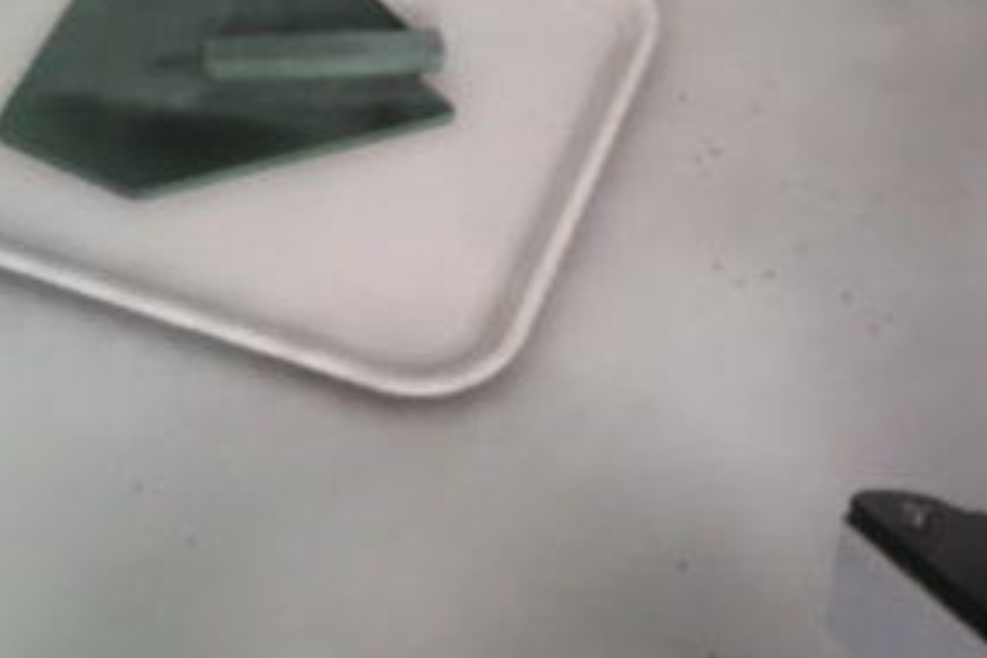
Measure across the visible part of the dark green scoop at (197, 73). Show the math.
Real size ≈ 11.8 cm
Edge pixels: (24, 73), (413, 73)
Size in the image = 413 - 24 = 389 px
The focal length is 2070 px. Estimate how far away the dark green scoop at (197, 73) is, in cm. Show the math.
Depth = focal length · real size / size in the image = 2070 · 11.8 / 389 = 62.8 cm
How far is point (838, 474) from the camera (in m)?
0.581
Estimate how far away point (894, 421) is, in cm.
59.5
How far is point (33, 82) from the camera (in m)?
0.630
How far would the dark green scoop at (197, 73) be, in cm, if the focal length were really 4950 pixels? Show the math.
Depth = focal length · real size / size in the image = 4950 · 11.8 / 389 = 150.2 cm
